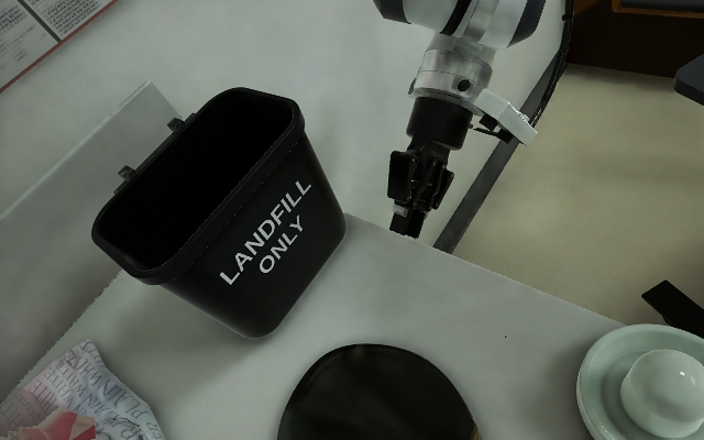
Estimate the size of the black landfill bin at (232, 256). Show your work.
Real size ~ 17.5 cm
Edges: (168, 290), (301, 112)
Size in pixels = sqrt((301 - 168)**2 + (290 - 112)**2) = 222 px
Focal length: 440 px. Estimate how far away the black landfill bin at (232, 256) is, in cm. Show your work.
Distance = focal length * real size / size in pixels = 440 * 17.5 / 222 = 34.7 cm
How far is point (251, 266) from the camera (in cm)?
38.0
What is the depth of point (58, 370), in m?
0.505
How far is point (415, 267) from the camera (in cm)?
43.6
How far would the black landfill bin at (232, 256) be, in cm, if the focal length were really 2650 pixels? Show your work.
Distance = focal length * real size / size in pixels = 2650 * 17.5 / 222 = 208.9 cm
